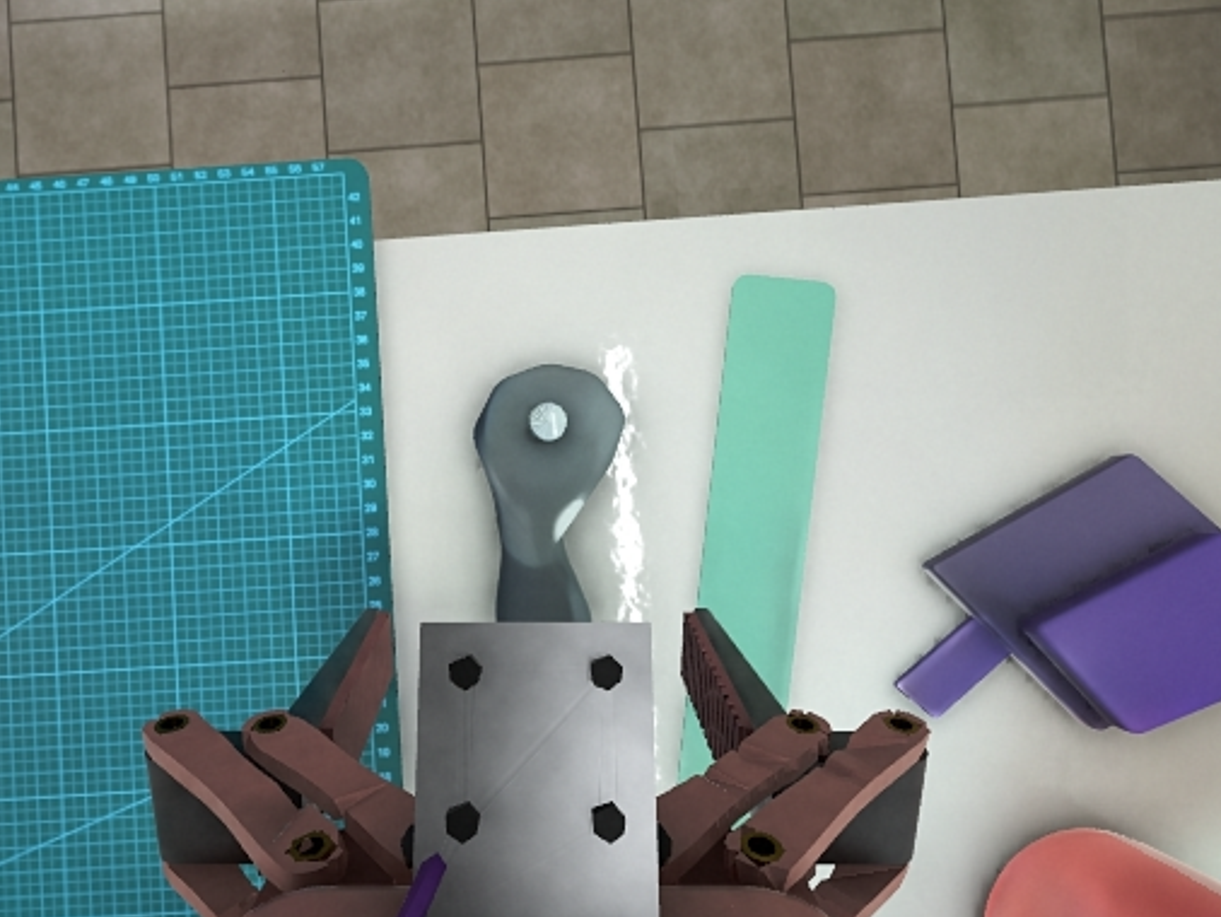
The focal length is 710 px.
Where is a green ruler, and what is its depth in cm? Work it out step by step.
Location: (778, 351)
Opposite edges: (709, 485), (813, 497)
Size in the image = sqrt((813 - 709)^2 + (497 - 485)^2) = 105 px
True size ≈ 4.4 cm
Distance from the camera = focal length * true size / size in the image = 710 * 4.4 / 105 = 29.8 cm
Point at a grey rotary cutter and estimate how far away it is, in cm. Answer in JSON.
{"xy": [573, 413], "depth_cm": 28.3}
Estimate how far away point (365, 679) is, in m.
0.17
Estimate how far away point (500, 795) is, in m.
0.08
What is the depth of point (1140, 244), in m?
0.30
